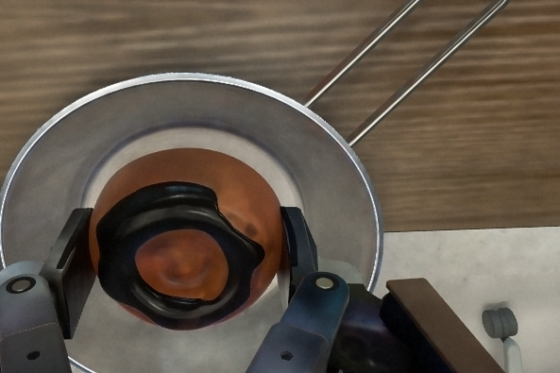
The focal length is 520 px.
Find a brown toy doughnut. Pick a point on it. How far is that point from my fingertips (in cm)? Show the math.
Where the fingertips would meet: pixel (188, 227), depth: about 17.5 cm
Brown toy doughnut: pixel (190, 264), depth: about 15.9 cm
Forward = object depth - fingertip depth = 15.9 - 17.5 = -1.6 cm
Right of the fingertips: about 0.2 cm
Down from the fingertips: about 1.0 cm
Distance = sqrt(forward^2 + right^2 + down^2) = sqrt((-1.6)^2 + 0.2^2 + 1.0^2) = 1.9 cm
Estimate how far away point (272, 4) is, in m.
0.172
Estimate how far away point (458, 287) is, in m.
1.095
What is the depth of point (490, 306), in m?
1.118
